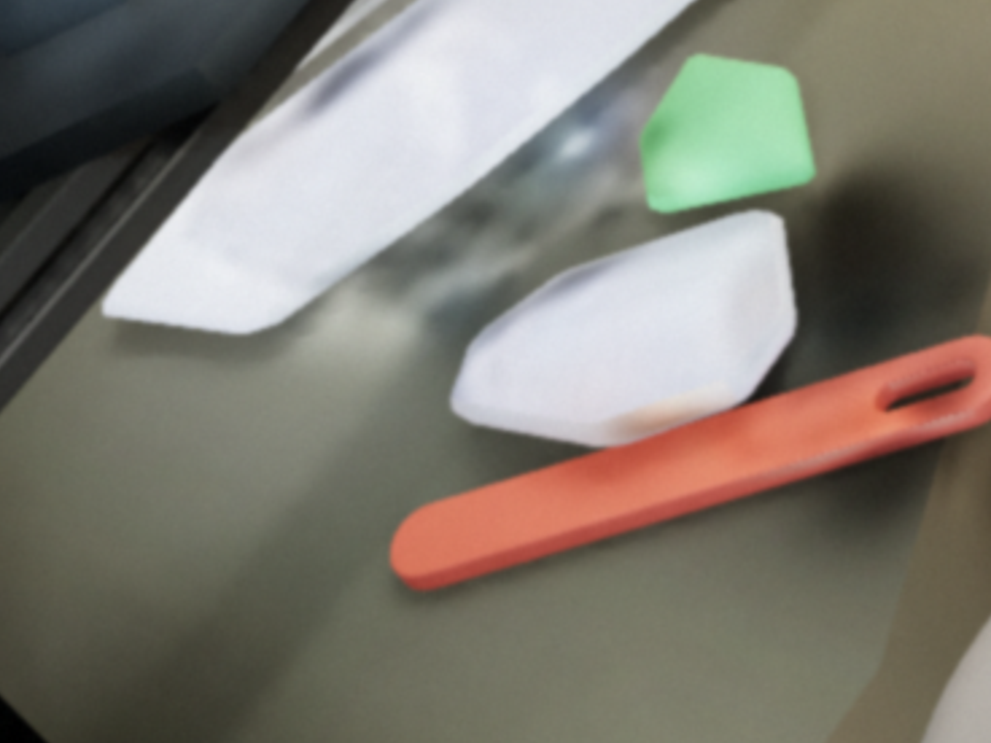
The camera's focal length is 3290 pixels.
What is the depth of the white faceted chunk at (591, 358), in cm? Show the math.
Actual size ≈ 9.5 cm
Edges: (452, 405), (791, 292)
Size in the image = √((791 − 452)² + (405 − 292)²) = 357 px
Depth = focal length × actual size / size in the image = 3290 × 9.5 / 357 = 87.5 cm
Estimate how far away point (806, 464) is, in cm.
79.0
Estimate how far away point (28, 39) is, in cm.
55.2
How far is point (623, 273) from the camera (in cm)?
83.2
